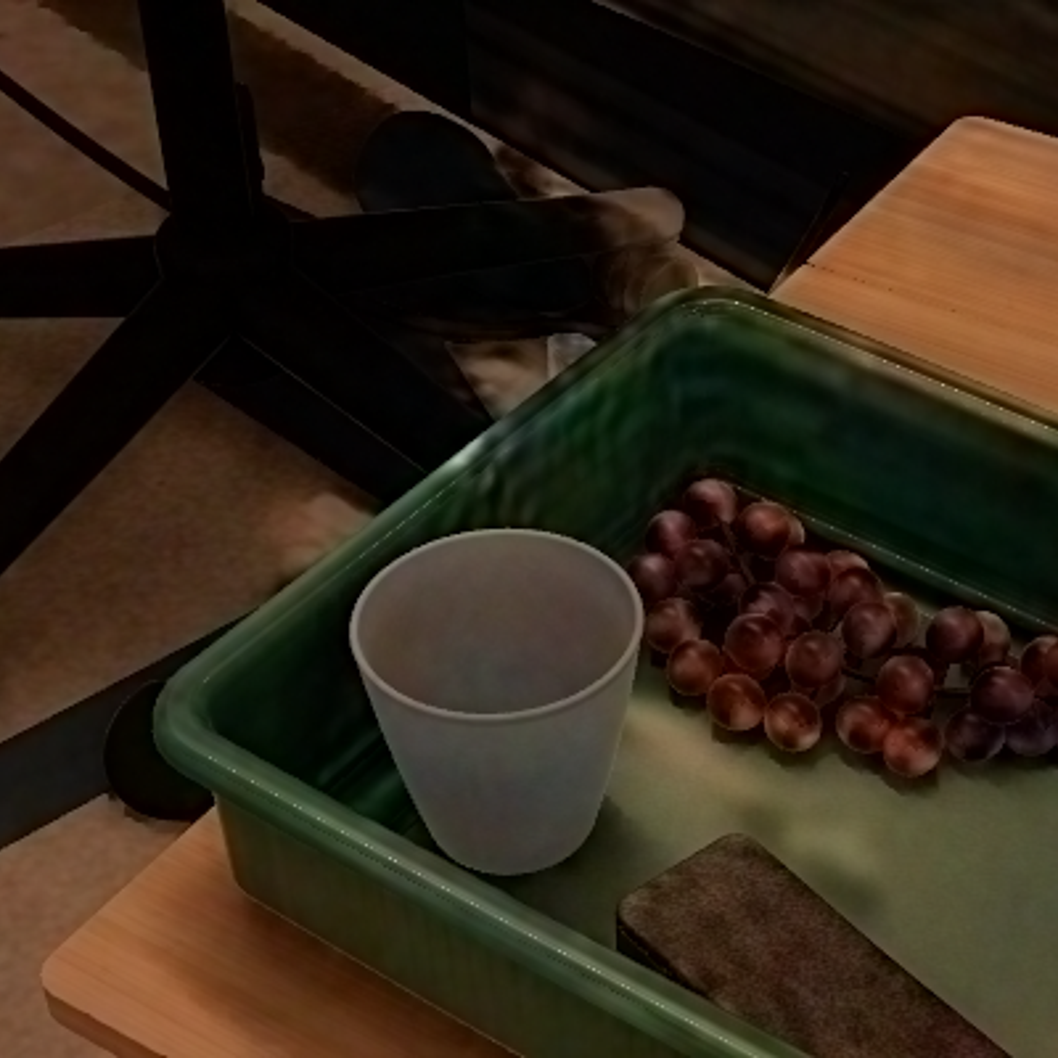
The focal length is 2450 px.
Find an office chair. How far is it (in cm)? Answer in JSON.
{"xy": [181, 318], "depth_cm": 153.6}
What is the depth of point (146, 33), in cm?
148.3
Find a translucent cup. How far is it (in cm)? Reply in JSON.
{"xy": [466, 670], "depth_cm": 74.7}
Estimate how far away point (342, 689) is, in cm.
74.5
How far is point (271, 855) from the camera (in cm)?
69.4
